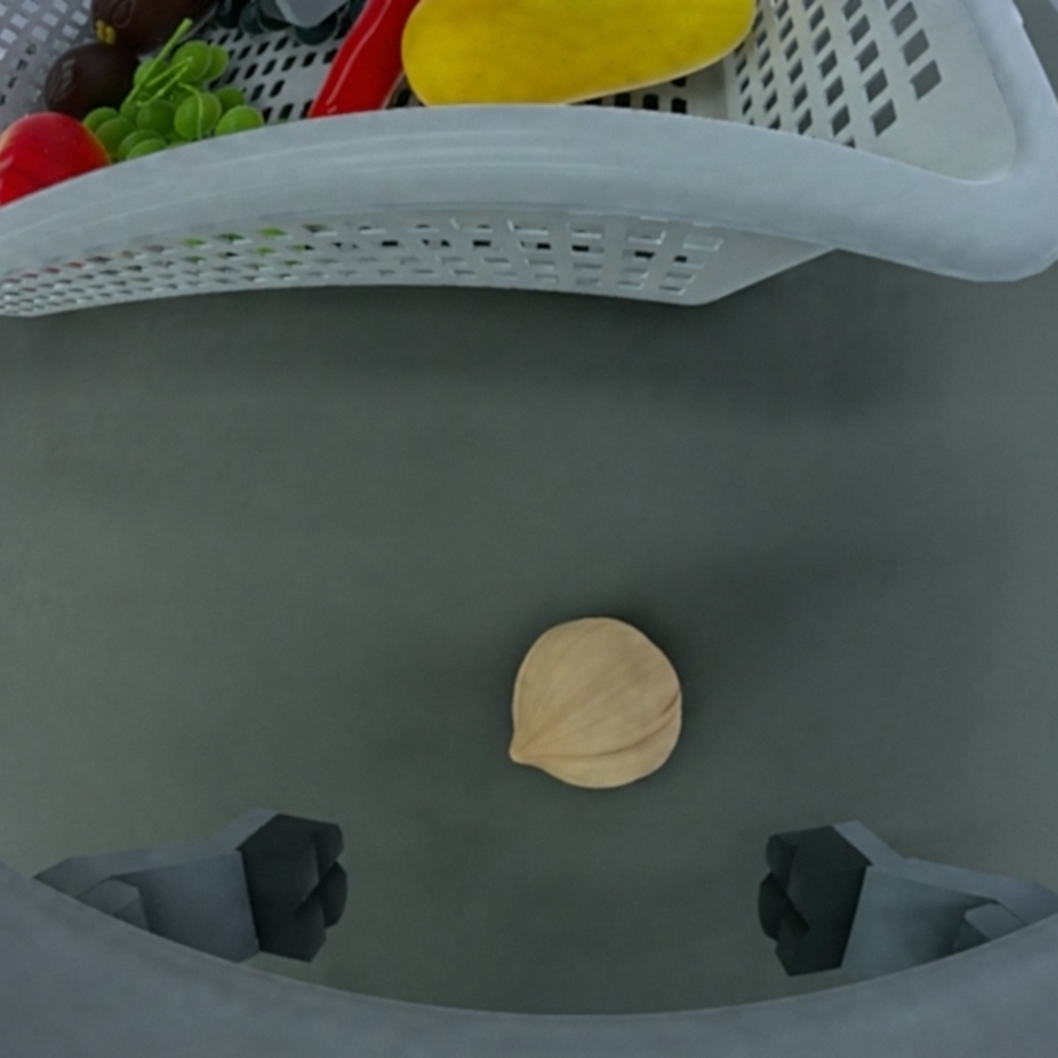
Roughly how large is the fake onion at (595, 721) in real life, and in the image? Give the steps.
True size ≈ 3.8 cm
Endpoints: (592, 786), (602, 618)
Apparent size = sqrt((602 - 592)^2 + (786 - 618)^2) = 168 px
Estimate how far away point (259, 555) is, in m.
0.163
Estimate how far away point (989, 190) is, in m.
0.045
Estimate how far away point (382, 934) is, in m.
0.155
